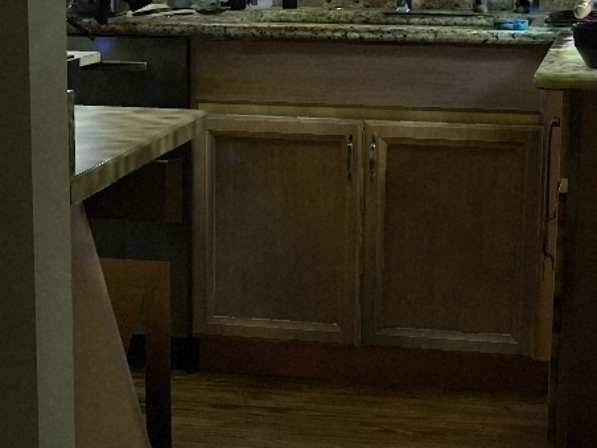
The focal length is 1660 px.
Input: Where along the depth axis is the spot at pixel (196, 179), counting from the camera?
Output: 4.13m
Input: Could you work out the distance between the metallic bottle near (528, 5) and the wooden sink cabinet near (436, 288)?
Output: 0.85m
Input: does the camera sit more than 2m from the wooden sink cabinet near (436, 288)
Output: yep
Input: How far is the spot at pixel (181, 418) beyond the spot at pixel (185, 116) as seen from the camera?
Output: 1.51m
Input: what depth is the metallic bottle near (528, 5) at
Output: 4.40m
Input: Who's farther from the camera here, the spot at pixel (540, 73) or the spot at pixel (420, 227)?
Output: the spot at pixel (420, 227)
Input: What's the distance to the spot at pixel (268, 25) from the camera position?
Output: 4.00m
